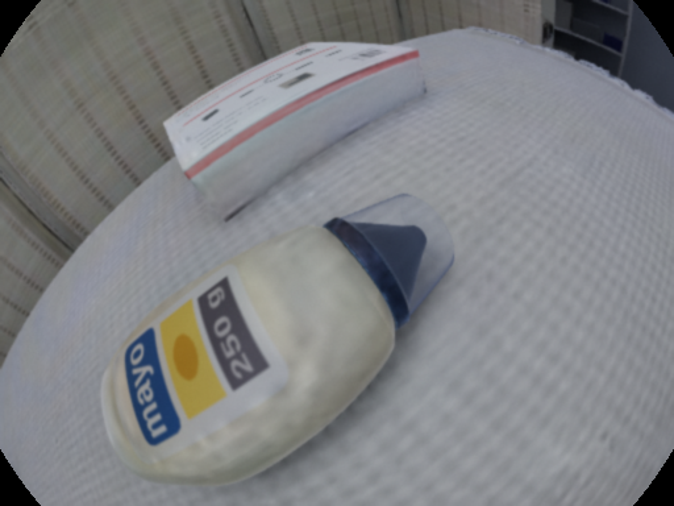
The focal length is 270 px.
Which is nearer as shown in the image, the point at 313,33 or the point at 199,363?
the point at 199,363

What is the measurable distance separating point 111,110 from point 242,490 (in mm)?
470

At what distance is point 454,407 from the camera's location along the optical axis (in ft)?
0.264

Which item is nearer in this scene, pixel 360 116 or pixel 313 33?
pixel 360 116

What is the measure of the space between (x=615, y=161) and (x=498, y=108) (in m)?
0.111

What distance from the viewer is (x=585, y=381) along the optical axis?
0.067 m

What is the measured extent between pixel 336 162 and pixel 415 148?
0.053m

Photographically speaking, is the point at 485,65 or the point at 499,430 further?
the point at 485,65

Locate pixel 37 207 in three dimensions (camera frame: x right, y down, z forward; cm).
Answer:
(-46.0, -7.0, 22.1)

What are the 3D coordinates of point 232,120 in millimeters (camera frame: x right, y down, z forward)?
(-68, -86, 152)

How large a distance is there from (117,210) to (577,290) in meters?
0.393

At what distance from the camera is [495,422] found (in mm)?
73

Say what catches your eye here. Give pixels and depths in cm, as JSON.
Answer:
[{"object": "mayonnaise bottle", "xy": [186, 363], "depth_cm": 6.6}, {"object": "white box", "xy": [317, 108], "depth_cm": 15.6}]

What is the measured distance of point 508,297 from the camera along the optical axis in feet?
0.320

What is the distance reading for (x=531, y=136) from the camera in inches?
5.86

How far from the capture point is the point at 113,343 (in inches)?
5.13

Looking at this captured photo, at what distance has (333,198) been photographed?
15.0 cm

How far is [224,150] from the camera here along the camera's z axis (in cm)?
13.6
